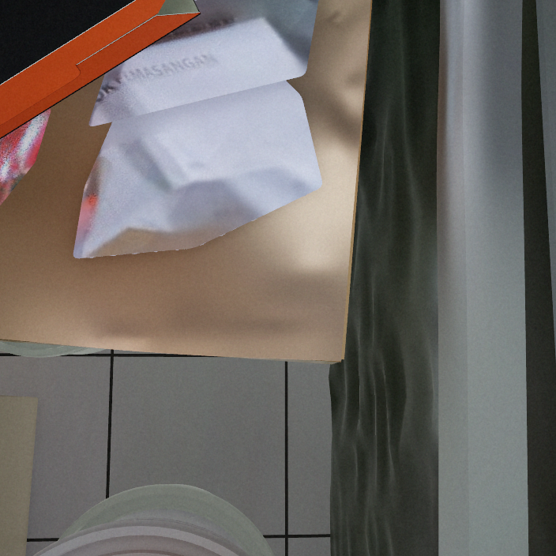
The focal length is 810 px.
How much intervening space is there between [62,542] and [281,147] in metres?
0.415

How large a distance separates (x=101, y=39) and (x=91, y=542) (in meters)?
0.490

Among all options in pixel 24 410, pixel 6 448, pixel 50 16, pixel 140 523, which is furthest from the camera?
pixel 24 410

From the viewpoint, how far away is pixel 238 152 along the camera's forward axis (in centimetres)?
50.2

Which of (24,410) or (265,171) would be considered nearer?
(265,171)

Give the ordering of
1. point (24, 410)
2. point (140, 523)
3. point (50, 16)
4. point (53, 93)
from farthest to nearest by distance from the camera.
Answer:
point (24, 410), point (140, 523), point (53, 93), point (50, 16)

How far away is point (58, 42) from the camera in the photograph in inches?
14.45

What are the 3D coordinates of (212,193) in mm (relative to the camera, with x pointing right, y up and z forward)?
(-41, 52, 500)

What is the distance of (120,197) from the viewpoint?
0.502 meters

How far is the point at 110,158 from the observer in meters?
0.505

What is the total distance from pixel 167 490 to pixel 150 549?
1.110 ft

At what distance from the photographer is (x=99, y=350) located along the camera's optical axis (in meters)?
1.388

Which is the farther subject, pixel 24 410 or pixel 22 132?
pixel 24 410

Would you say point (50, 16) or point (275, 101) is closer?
point (50, 16)

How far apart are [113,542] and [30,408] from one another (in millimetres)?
678

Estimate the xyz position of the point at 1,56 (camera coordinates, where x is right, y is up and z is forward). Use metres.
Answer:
(-0.126, 0.101, 0.370)

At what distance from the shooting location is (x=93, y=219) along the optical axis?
0.500m

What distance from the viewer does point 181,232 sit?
0.497 m

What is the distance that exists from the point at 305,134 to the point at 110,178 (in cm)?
12.4

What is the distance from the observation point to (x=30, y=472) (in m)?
1.364

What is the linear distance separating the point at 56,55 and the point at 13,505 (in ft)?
3.409

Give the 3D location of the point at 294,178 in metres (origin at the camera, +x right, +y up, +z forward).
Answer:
(0.010, 0.062, 0.499)

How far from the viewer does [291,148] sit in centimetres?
50.1
